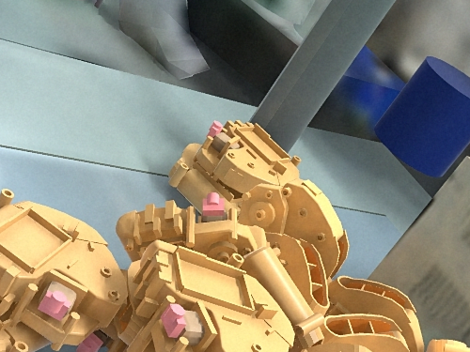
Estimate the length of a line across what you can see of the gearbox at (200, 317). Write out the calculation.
Actual size ≈ 8.0 cm
Edge pixels: (137, 307), (294, 334)
Size in the image = √((294 − 137)² + (334 − 307)²) = 159 px
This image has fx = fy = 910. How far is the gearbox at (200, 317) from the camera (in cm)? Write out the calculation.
Distance = focal length × actual size ÷ size in the image = 910 × 8.0 ÷ 159 = 45.8 cm
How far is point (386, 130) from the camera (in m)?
0.887
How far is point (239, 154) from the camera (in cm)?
65.7
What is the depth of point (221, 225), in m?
0.505
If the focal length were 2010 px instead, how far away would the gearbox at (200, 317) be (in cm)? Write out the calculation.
Distance = focal length × actual size ÷ size in the image = 2010 × 8.0 ÷ 159 = 101.1 cm
